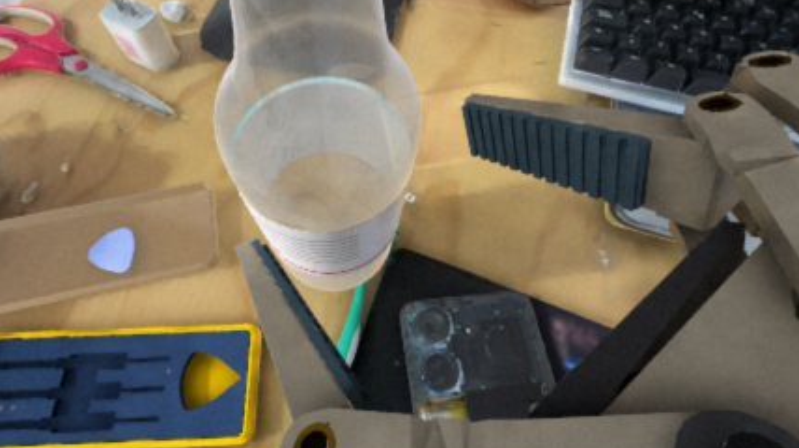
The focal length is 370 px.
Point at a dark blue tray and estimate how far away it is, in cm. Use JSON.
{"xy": [81, 389], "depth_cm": 21.0}
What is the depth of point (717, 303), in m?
0.049
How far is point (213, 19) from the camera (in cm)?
33.7
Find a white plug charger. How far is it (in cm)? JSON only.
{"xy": [148, 36], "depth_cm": 29.5}
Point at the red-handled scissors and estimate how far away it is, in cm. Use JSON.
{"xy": [92, 73], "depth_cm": 31.3}
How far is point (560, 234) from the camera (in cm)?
25.8
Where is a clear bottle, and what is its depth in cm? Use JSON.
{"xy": [297, 127], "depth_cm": 8.9}
